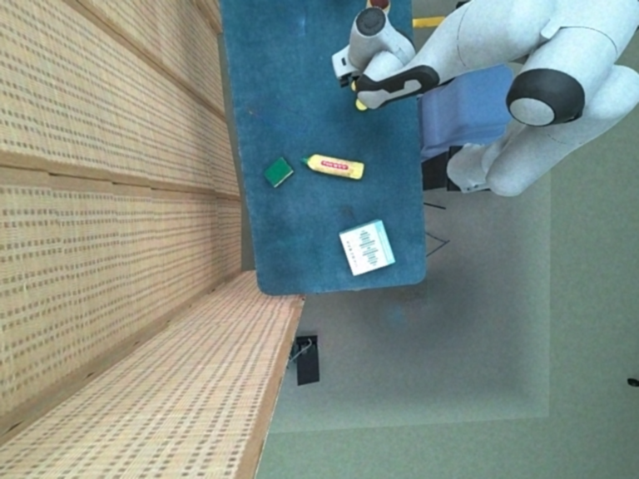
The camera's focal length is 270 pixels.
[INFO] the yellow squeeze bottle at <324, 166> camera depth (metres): 1.023
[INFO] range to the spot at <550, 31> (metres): 0.410
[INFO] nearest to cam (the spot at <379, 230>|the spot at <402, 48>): spot at <402, 48>
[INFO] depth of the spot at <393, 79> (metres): 0.610
